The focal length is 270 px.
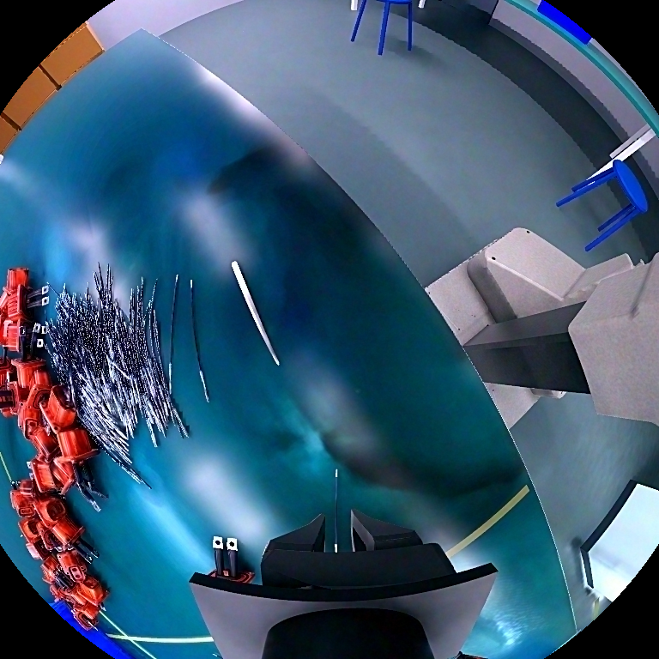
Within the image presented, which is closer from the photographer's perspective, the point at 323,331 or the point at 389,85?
the point at 323,331

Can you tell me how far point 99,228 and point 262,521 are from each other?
1.059ft

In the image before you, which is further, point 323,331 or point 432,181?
point 432,181

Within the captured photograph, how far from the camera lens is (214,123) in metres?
0.213

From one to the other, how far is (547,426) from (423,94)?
185.5cm

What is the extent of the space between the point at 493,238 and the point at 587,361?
3.002 feet

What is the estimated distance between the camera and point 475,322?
687 mm

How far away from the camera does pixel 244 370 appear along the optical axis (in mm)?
186

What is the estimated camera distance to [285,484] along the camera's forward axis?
177 mm

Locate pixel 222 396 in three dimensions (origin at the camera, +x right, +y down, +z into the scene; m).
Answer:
(-0.078, 0.049, 0.184)

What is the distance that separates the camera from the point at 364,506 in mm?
175

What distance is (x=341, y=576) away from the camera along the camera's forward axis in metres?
0.067

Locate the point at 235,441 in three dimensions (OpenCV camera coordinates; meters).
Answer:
(-0.069, 0.083, 0.180)

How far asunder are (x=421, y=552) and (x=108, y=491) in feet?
0.932

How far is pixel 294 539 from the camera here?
0.089 meters

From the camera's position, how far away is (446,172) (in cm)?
101.3

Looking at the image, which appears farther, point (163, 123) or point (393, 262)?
point (163, 123)
